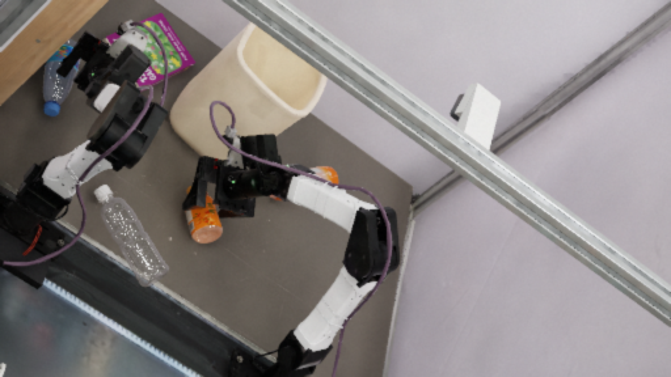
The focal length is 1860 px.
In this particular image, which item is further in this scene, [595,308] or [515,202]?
[595,308]

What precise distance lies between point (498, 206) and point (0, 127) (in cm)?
112.2

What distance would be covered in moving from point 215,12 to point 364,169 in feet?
1.672

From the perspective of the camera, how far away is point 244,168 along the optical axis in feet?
12.100

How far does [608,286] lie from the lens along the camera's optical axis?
11.514 ft

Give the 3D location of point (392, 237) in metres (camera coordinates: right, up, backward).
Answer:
(0.107, -0.092, -3.470)

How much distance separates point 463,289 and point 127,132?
3.575 ft

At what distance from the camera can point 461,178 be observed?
4248 millimetres

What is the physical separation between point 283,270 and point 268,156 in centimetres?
36.6

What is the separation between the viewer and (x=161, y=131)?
12.632 ft

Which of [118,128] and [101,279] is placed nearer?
[118,128]

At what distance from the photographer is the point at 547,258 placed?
3.752m

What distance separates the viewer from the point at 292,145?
4109mm

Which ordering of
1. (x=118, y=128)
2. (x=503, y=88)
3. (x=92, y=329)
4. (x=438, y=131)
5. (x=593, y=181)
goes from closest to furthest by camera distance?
(x=438, y=131), (x=118, y=128), (x=92, y=329), (x=593, y=181), (x=503, y=88)

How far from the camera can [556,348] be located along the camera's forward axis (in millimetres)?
3535

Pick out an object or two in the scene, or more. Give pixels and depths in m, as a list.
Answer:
- clear plastic bottle [117, 217]: 3.567 m

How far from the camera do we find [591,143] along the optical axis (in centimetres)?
386.8

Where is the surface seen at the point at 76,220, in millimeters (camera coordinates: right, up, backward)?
(-497, -62, -3565)
